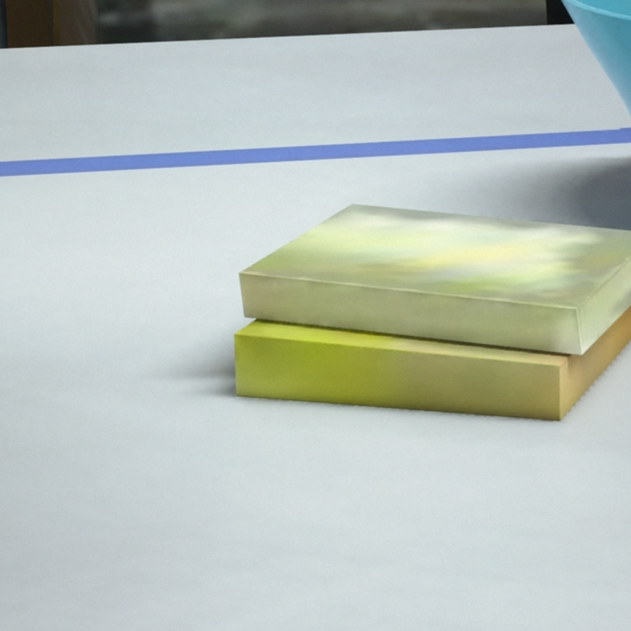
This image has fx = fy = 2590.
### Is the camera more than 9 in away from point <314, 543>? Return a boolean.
true

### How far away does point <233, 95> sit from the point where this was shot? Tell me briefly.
About 37.9 in from the camera.

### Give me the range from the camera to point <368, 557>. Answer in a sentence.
That's 19.1 in.

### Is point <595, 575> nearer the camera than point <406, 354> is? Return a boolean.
true

